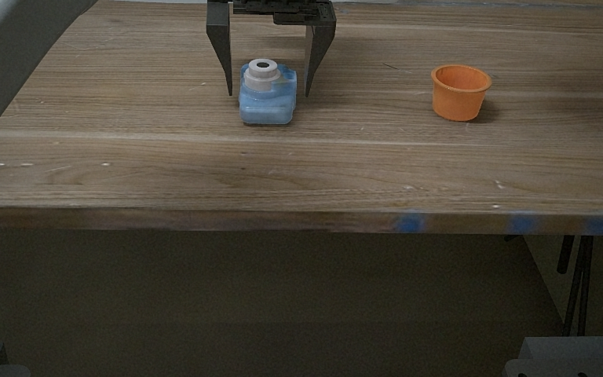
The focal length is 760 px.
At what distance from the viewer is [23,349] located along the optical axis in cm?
163.4

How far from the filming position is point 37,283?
5.912ft

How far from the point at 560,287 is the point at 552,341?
135.5 cm

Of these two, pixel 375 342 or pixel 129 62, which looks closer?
pixel 129 62

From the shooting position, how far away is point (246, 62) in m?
0.866

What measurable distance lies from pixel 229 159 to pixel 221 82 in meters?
0.153

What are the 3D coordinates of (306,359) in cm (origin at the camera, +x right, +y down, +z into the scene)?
(1.1, 37.4, 165.6)

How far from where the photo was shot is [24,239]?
1.933 metres

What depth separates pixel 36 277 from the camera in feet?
5.969

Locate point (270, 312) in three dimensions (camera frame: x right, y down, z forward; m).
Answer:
(-0.072, 0.289, 1.768)

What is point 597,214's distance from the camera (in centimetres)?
66.3

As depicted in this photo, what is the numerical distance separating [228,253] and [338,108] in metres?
1.190

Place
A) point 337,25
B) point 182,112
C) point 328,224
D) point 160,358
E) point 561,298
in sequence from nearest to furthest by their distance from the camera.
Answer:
1. point 328,224
2. point 182,112
3. point 337,25
4. point 160,358
5. point 561,298

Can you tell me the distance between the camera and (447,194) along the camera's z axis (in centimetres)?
67.3

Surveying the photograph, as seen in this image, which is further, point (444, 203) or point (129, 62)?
point (129, 62)

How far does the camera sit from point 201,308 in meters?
1.766

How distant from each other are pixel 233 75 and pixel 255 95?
0.324 feet
